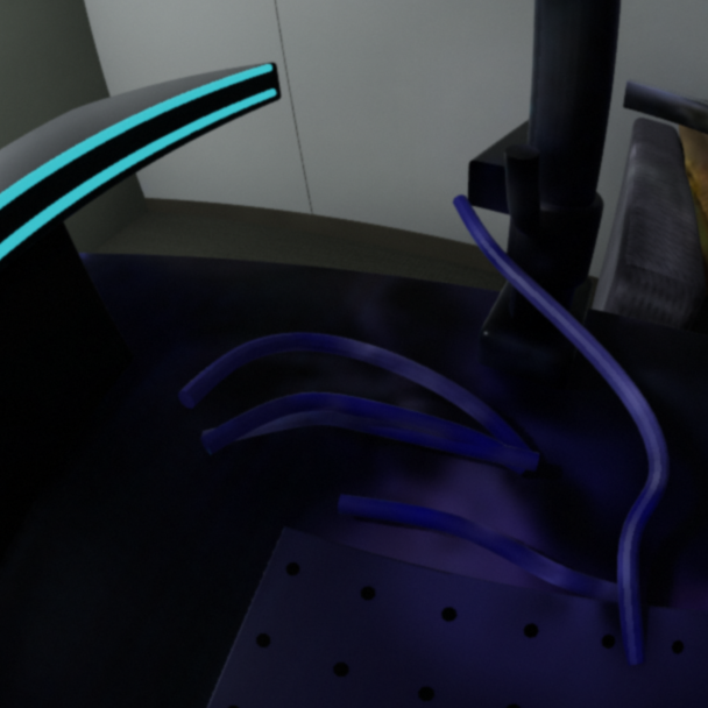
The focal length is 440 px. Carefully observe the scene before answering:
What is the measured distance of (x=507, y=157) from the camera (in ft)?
0.391

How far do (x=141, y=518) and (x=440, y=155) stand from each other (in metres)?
1.376

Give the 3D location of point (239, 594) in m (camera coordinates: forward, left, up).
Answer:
(0.135, 0.042, -0.083)

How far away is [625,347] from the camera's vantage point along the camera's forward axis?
0.194 metres

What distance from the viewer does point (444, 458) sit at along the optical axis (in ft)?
0.542

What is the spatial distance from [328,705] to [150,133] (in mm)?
238

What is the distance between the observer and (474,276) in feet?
4.821

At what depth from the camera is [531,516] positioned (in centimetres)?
14.2

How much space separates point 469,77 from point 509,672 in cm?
133.6

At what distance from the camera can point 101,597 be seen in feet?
0.443

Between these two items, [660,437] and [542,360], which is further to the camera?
[542,360]

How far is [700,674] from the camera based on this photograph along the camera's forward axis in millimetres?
78

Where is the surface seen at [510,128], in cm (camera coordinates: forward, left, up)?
(110.5, -43.4, 65.8)

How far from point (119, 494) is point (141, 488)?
1.2 centimetres

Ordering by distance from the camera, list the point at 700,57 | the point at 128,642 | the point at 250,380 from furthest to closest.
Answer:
the point at 700,57
the point at 250,380
the point at 128,642

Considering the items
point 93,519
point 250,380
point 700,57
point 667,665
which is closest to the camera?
point 667,665

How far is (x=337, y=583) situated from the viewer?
0.123 meters

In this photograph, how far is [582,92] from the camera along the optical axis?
0.108 metres

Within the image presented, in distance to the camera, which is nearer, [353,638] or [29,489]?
[353,638]

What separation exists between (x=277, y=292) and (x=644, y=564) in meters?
0.228

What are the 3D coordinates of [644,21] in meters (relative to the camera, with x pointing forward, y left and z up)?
(0.689, -0.669, 0.831)

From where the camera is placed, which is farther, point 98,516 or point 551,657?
point 98,516

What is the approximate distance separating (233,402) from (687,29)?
4.074ft
